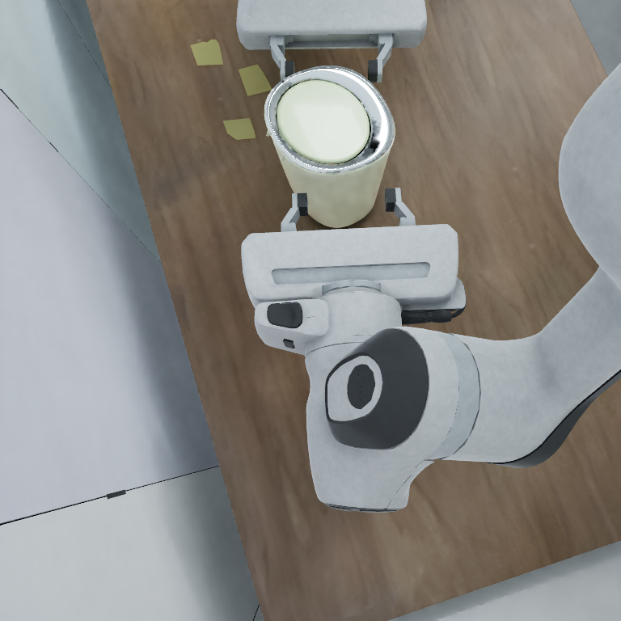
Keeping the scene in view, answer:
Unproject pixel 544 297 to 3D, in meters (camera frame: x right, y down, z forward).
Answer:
(0.272, -0.015, 0.749)

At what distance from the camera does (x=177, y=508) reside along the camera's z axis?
0.736 metres

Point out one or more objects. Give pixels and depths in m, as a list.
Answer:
- cream colored bin [329, 98]: 0.638 m

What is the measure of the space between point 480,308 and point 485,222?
105mm

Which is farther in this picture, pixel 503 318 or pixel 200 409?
pixel 200 409

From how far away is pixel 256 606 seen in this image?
3.368 ft

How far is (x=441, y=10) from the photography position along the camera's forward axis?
824 millimetres

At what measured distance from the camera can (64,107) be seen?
818 millimetres

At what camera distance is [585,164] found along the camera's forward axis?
312 millimetres

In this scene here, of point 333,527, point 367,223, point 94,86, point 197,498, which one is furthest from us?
point 94,86

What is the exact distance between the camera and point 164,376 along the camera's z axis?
895mm

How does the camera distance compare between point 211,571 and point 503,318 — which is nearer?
point 503,318

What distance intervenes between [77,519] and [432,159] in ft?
1.845

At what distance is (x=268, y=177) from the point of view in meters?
0.784

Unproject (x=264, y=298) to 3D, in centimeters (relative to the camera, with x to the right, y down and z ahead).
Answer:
(-4.0, -1.0, 57.1)

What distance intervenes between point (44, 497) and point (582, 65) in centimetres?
77.1

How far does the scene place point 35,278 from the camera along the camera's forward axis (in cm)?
52.5

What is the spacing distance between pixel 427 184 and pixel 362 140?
174 millimetres
